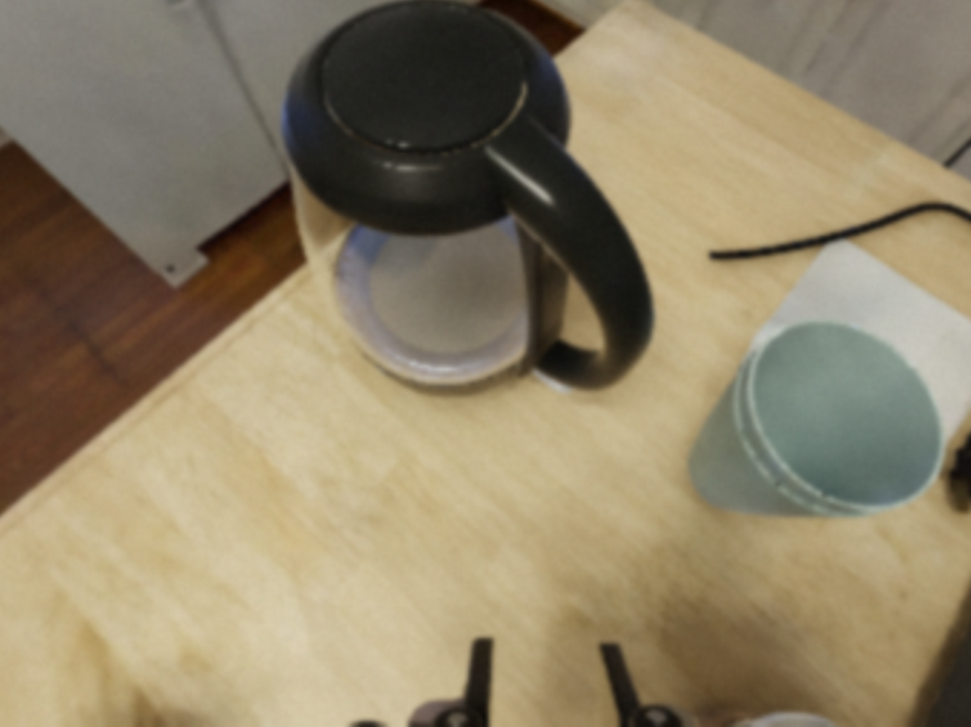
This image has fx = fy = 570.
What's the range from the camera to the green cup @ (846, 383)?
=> 30.2 centimeters
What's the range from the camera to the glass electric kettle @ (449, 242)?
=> 23.4 centimeters
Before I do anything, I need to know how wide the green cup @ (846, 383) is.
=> 9.0 centimeters
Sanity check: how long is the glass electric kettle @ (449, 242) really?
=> 22.1 centimeters
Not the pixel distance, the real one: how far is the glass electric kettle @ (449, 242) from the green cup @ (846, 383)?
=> 22.5 centimeters
